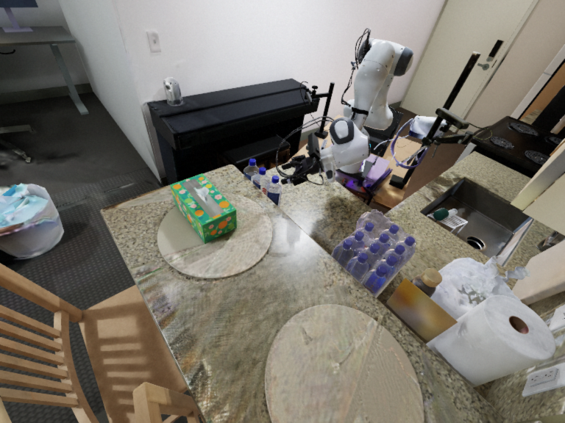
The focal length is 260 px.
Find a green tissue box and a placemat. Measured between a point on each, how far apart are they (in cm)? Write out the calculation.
Green tissue box: pixel (191, 203), depth ≈ 84.5 cm
Placemat: pixel (219, 260), depth ≈ 81.3 cm
Offset across the image ≈ 20.2 cm
Depth offset = 84.5 − 81.3 = 3.2 cm
Straight-line distance = √(offset across the image² + depth offset²) = √(20.2² + 3.2²) = 20.5 cm
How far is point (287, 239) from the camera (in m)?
0.913
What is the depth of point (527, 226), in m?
1.344
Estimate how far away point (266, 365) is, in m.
0.624
